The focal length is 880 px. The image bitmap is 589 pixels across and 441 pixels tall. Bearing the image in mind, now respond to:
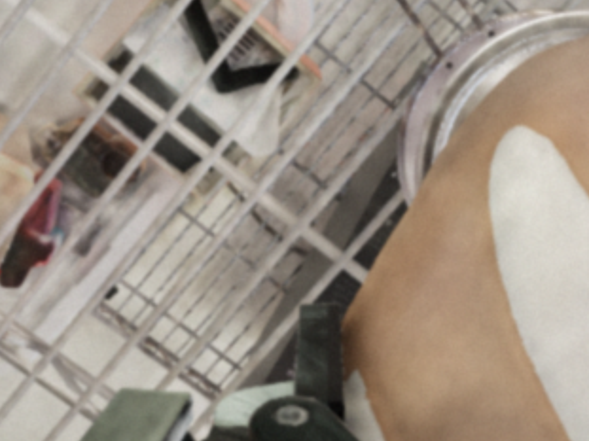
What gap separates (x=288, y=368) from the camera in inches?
33.59

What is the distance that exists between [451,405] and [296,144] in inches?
7.21

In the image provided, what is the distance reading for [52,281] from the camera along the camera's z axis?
0.792 metres

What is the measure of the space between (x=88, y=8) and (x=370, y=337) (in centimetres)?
62.4

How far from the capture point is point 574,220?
12.7cm

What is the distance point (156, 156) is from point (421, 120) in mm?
420

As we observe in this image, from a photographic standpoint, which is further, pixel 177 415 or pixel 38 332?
pixel 38 332

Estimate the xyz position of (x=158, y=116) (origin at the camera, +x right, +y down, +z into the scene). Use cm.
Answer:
(-4.7, -3.6, 30.8)

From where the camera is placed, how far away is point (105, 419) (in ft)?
0.368

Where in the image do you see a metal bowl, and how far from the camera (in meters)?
(411, 118), 0.297 meters

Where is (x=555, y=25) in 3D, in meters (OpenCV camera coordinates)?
(0.078, -0.058, 0.257)

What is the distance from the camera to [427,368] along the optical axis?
0.135m

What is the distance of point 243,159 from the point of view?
676 mm

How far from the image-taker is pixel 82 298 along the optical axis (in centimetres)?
78.7

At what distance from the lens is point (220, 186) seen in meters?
0.684

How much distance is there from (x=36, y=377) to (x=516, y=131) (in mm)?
250
